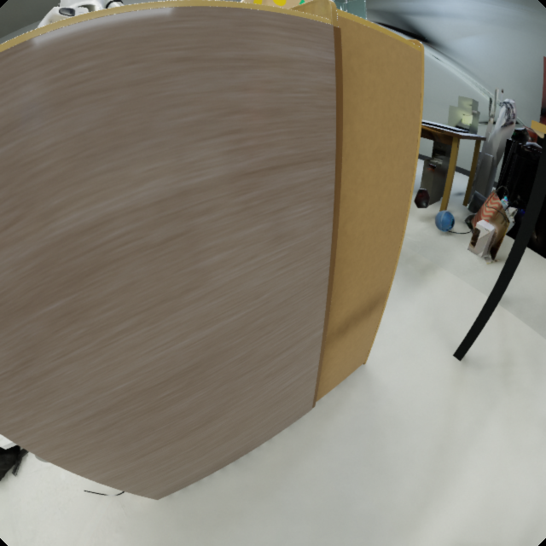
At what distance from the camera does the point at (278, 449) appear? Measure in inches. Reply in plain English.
Close to 27.6 inches.
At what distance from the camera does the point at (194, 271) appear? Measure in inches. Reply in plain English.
Close to 11.2 inches.
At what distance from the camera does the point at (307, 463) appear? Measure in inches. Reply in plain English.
Close to 25.8 inches.
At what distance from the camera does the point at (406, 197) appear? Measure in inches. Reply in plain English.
Close to 20.3 inches.
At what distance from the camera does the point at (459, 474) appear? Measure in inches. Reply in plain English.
Close to 20.3 inches.
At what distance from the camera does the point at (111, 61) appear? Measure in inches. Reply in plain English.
Close to 5.2 inches.
